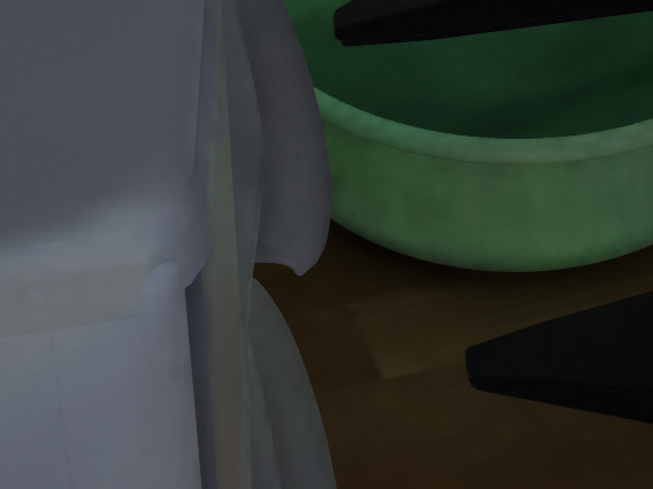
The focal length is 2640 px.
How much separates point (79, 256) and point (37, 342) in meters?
0.011

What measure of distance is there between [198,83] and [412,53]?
48.0 centimetres

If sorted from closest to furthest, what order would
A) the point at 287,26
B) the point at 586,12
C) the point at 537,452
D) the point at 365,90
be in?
the point at 586,12
the point at 287,26
the point at 537,452
the point at 365,90

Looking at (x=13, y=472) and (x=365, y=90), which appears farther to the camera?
(x=365, y=90)

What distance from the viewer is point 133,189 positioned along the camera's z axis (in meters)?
0.238

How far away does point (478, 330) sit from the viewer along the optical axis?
0.654 metres

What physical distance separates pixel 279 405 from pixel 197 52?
20.9 centimetres

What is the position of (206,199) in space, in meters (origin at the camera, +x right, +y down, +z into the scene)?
(-0.011, -0.004, 0.243)

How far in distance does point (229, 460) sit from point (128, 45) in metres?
0.061

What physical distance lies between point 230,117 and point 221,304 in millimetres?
97

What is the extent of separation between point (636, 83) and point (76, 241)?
493mm

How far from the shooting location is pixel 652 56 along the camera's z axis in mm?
723

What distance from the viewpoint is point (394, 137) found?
2.047ft

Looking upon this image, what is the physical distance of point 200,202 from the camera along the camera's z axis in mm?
242

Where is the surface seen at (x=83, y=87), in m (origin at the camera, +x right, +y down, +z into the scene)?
(-0.023, -0.015, 0.249)

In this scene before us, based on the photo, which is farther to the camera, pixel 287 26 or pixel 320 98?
pixel 320 98

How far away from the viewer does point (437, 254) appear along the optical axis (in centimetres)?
65.5

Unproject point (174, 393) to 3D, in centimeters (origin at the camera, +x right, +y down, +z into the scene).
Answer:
(-1.4, 1.4, 25.0)

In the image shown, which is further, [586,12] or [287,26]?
[287,26]

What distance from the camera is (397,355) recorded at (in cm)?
64.8

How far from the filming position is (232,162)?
1.214ft

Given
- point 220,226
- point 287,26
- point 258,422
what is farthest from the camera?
point 258,422

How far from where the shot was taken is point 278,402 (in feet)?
1.501
